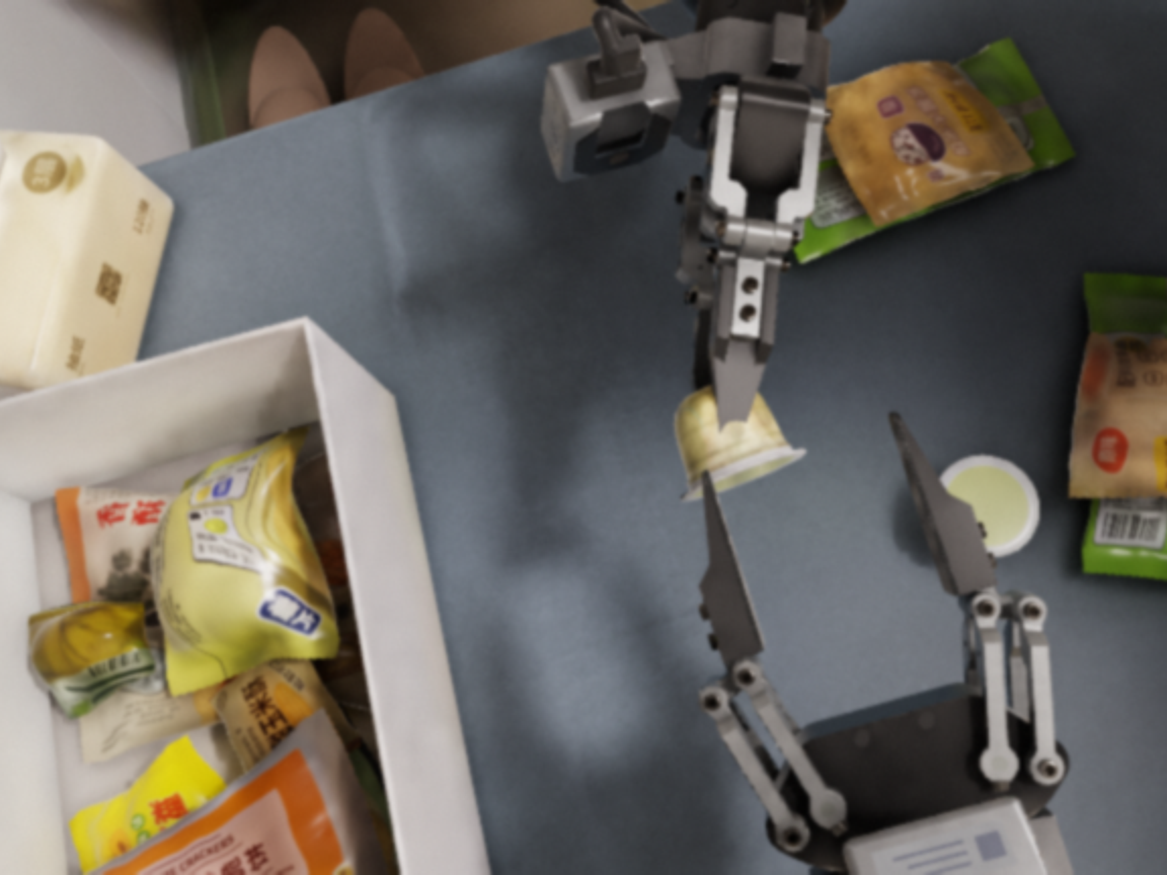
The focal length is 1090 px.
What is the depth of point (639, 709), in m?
0.531
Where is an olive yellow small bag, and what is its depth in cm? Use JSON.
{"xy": [73, 651], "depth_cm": 51.9}
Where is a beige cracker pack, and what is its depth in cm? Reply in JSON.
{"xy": [1155, 434], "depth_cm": 49.8}
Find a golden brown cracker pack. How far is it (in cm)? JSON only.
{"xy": [947, 146], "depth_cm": 55.3}
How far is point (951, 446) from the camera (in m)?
0.544
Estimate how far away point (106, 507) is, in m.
0.563
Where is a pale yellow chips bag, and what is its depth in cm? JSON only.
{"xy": [213, 614], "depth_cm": 48.8}
